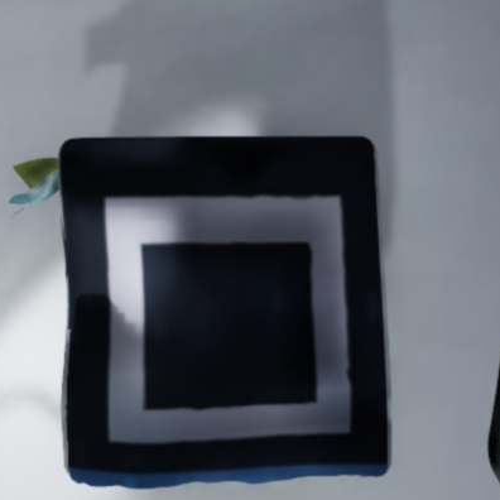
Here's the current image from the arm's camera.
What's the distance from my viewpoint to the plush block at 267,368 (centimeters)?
18.9 cm
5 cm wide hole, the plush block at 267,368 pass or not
No
